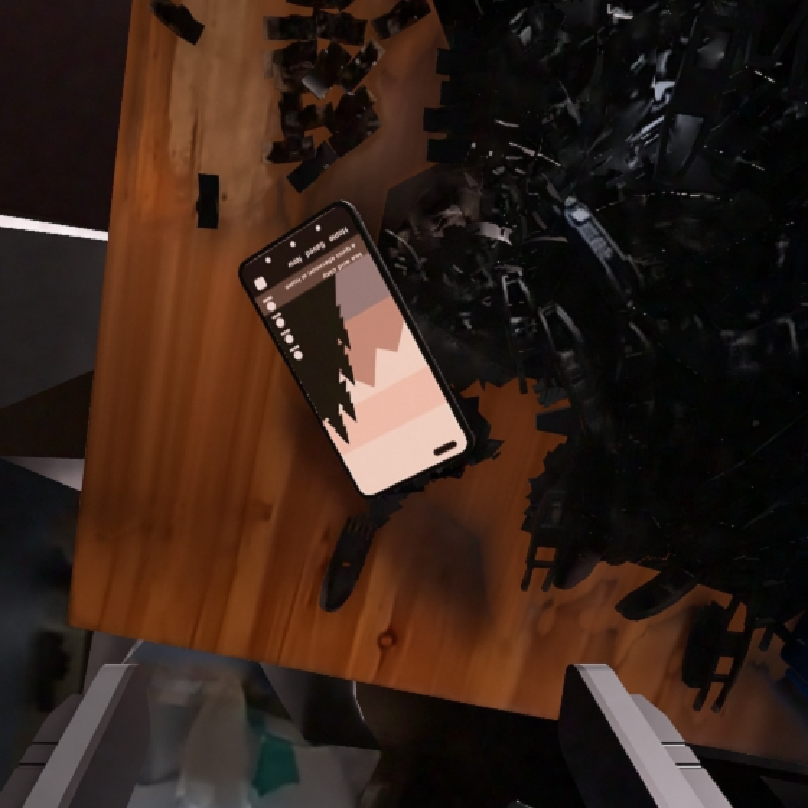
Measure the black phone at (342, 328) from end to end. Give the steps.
Physical size ≈ 16.5 cm
Opposite edges: (290, 230), (421, 477)
Size in the image = √((421 - 290)² + (477 - 230)²) = 280 px
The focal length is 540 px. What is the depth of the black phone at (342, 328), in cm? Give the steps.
Depth = focal length · physical size / size in the image = 540 · 16.5 / 280 = 31.8 cm
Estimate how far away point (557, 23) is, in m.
0.28
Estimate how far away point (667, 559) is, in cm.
36.7
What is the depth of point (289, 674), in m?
0.72
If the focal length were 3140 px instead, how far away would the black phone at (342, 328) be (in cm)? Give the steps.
Depth = focal length · physical size / size in the image = 3140 · 16.5 / 280 = 185.0 cm
